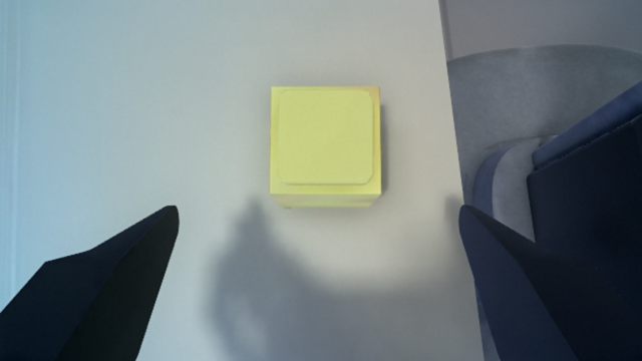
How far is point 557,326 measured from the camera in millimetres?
68

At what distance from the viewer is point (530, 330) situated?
0.253 ft

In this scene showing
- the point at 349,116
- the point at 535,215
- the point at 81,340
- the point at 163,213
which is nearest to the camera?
the point at 81,340

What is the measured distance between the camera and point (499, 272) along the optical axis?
0.09 meters

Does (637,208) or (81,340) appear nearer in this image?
(81,340)

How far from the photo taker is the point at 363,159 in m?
0.14

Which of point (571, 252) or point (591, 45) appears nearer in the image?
point (571, 252)

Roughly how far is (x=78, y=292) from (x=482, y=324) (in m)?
0.62

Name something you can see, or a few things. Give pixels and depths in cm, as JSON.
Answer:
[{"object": "yellow square brick", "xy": [305, 120], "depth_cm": 13.8}]

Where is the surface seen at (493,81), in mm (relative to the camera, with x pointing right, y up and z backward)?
(233, 134, -676)

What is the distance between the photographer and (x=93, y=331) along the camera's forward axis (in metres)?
0.07

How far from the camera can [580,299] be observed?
74 millimetres

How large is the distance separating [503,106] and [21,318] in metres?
0.67

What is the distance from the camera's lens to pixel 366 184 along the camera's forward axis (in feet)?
0.46

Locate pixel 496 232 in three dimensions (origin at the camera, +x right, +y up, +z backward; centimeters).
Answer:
(3.4, -1.0, -9.7)

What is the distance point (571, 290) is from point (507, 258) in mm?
13

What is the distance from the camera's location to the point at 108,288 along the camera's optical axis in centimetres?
7.8
